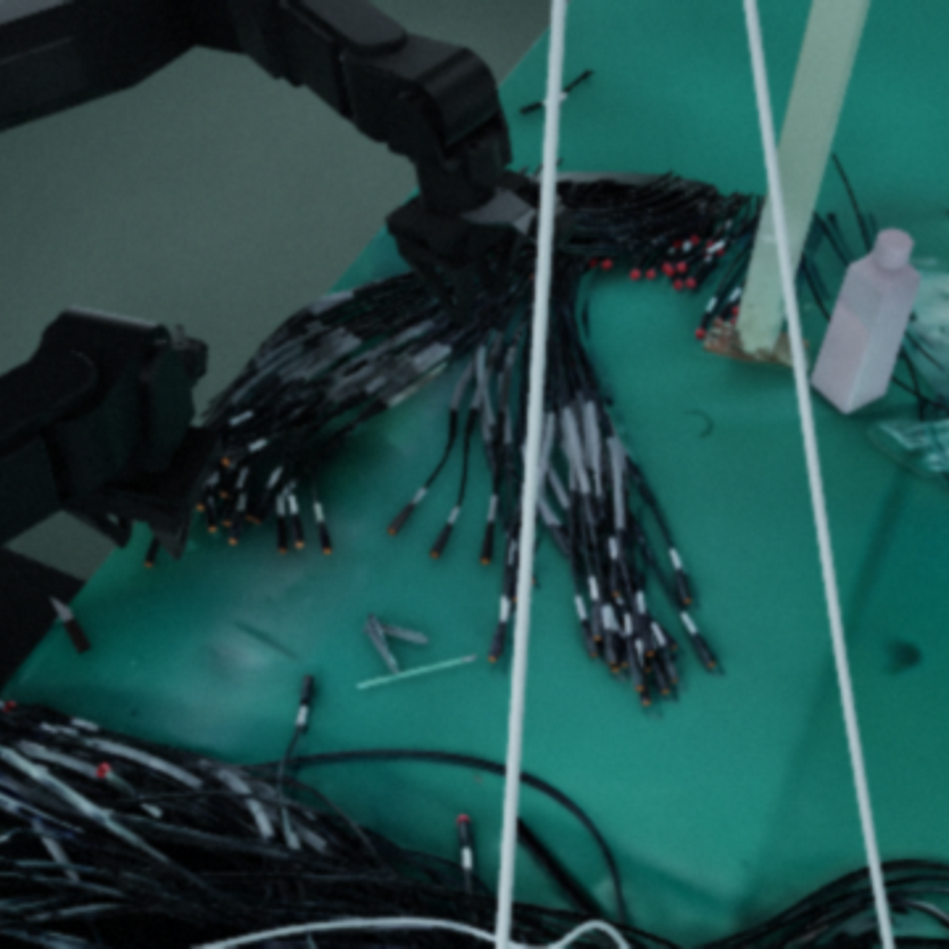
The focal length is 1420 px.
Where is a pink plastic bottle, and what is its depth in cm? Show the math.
Pixel: (868, 286)
Edges: (830, 322), (899, 345)
Size in pixels = √((899 - 830)² + (345 - 322)²) = 73 px
Real size ≈ 6.6 cm
Distance from the camera = focal length × real size / size in pixels = 1420 × 6.6 / 73 = 128.4 cm
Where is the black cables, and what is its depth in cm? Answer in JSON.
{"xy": [676, 264], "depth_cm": 142.9}
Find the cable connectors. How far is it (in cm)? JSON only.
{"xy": [486, 549], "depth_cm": 118.1}
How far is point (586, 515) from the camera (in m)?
1.208
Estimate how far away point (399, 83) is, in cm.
100.0
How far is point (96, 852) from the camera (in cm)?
94.2
